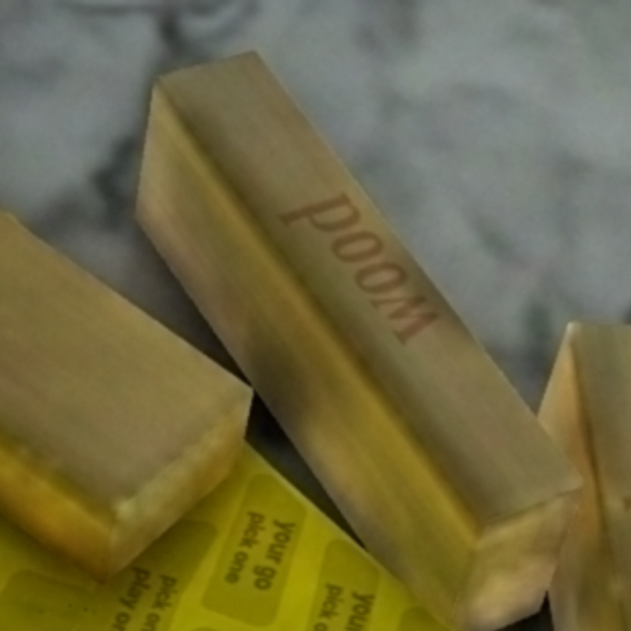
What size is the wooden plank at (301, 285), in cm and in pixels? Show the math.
Real size: about 7.9 cm
Edges: (152, 90), (542, 602)
Apparent size = sqrt((542 - 152)^2 + (602 - 90)^2) = 644 px
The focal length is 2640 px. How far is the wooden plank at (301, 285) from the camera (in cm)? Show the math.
Depth = focal length * real size / apparent size = 2640 * 7.9 / 644 = 32.4 cm
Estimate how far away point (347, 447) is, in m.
0.31
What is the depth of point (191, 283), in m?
0.33
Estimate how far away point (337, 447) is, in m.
0.31
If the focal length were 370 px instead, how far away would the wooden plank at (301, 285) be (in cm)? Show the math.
Depth = focal length * real size / apparent size = 370 * 7.9 / 644 = 4.5 cm
